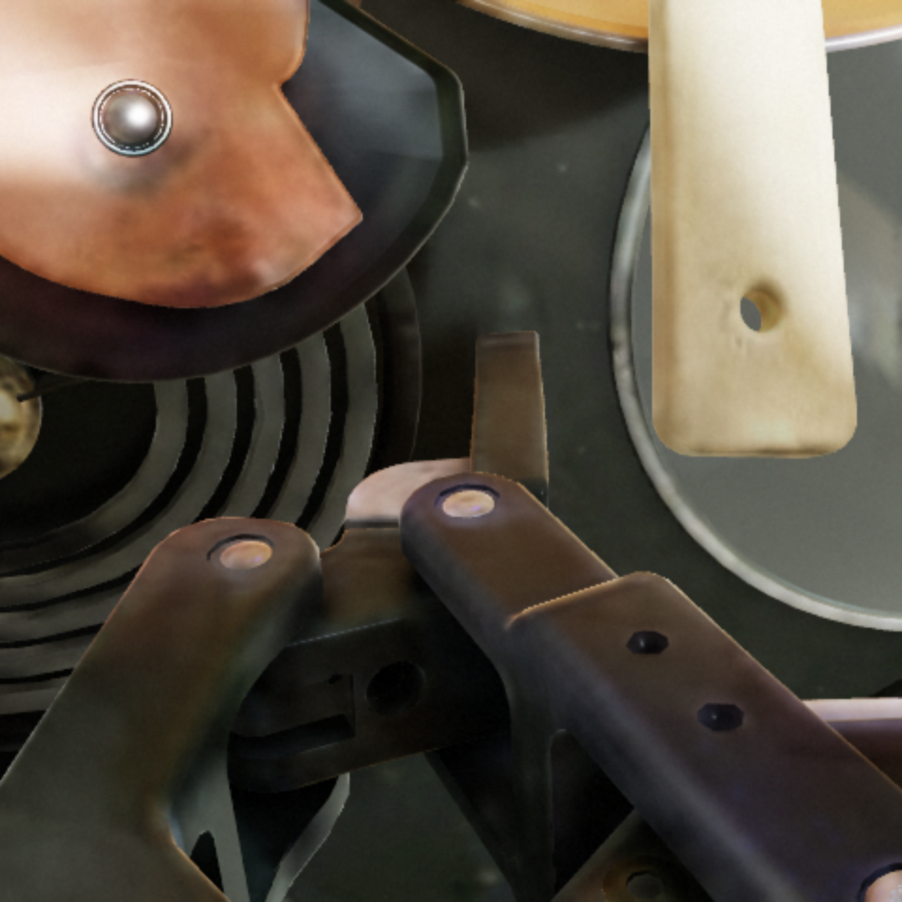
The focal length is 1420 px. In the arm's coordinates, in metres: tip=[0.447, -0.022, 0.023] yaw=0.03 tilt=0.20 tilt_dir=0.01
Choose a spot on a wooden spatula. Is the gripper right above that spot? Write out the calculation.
Wooden spatula: at (707, 68)
Where the gripper would land: (744, 327)
Gap right in the picture: about 0.001 m
Gap up in the picture: about 0.029 m
Picture right, in the arm's axes = (cos(yaw), sin(yaw)) = (cos(0.03), sin(0.03)) = (1.000, 0.030)
Picture up, in the arm's axes = (-sin(yaw), cos(yaw)) = (-0.030, 1.000)
Move = gap right * picture right + gap up * picture up = 0.001 * (1.000, 0.030) + 0.029 * (-0.030, 1.000) = (0.000, 0.029) m
Goal = tip + move = (0.447, -0.022) + (0.000, 0.029) = (0.447, 0.007) m
Distance to move = sqrt(0.000^2 + 0.029^2) = 0.029 m
Lined up (within 0.02 m)? 0.029 >= 0.02, so no
